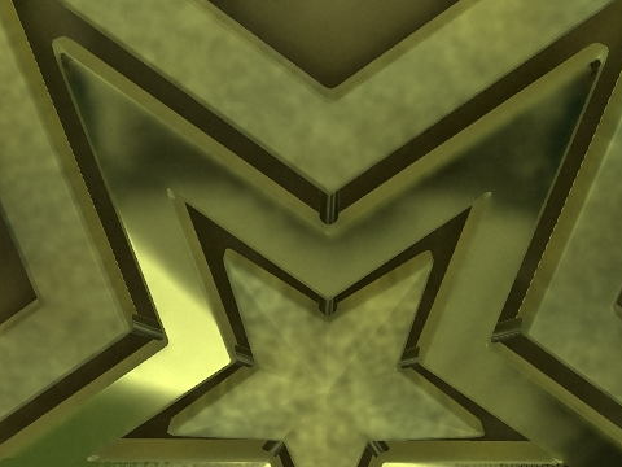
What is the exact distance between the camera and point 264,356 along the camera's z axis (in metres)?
0.101

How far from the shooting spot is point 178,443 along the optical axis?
0.107 m

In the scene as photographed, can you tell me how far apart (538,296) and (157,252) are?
0.130 feet

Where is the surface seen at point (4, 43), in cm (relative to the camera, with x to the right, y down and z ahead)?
(-2.9, -1.8, 9.1)

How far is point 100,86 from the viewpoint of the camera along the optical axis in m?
0.092

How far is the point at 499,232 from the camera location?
96 millimetres

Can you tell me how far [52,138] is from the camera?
0.094 meters

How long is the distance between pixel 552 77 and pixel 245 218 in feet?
0.110

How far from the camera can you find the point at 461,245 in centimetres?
9.8

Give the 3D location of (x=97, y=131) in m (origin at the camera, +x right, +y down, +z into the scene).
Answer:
(-0.021, -0.010, 0.093)

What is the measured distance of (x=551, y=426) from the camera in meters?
0.103

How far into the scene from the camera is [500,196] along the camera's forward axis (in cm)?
9.5

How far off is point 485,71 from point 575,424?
0.040 meters

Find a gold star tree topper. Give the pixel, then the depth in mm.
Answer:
[334,405], 102 mm
